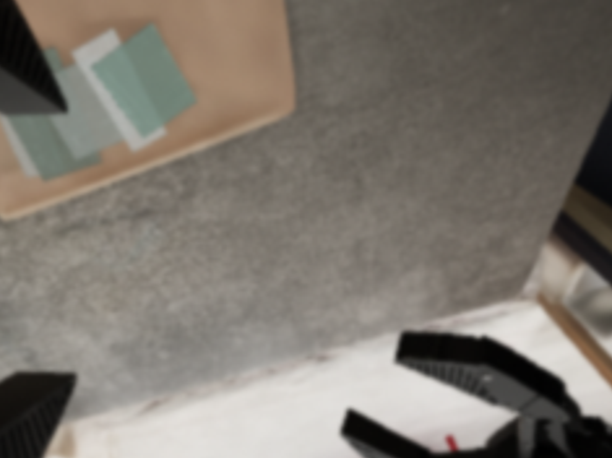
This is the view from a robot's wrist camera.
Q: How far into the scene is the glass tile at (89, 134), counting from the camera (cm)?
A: 26
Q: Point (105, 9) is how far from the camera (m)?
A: 0.23
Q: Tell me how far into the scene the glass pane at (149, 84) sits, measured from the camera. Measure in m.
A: 0.26
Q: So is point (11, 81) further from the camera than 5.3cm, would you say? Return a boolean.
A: true
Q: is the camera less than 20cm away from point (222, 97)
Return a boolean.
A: false
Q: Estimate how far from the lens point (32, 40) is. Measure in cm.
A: 13
